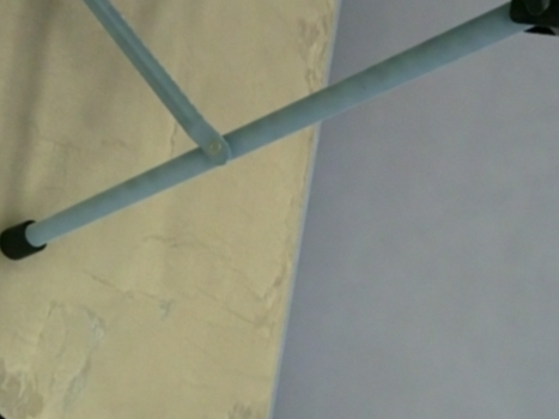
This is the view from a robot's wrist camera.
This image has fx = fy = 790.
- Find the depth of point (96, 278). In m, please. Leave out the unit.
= 0.513
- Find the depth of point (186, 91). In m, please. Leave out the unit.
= 0.567
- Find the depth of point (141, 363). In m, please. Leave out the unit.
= 0.565
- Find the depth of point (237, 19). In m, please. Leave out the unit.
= 0.609
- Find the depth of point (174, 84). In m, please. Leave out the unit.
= 0.376
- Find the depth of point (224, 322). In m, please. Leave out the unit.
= 0.650
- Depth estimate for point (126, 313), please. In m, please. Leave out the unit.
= 0.543
